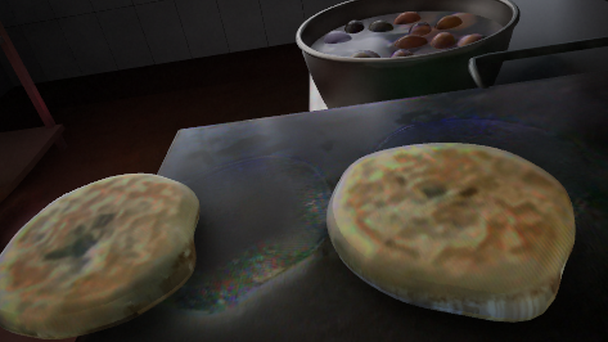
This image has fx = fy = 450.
How much distance lies between the pale pie at (x=471, y=203) and point (x=248, y=279), point to point?
The distance is about 4.8 in.

Q: distance between point (x=388, y=288) and the reddish-brown egg at (x=402, y=17)?
Somewhere around 23.7 in.

Which sits in front relative to the camera, the reddish-brown egg at (x=402, y=17) or the pale pie at (x=471, y=203)?
The nearer one is the pale pie.

Point (x=248, y=279): more than 5 in from the lens or not?
Yes.

In this picture, how far from the camera is point (x=544, y=37)?
Roughly 31.6 in.

Of point (x=363, y=318) and point (x=282, y=158), is the latter farther from the camera?
Yes.

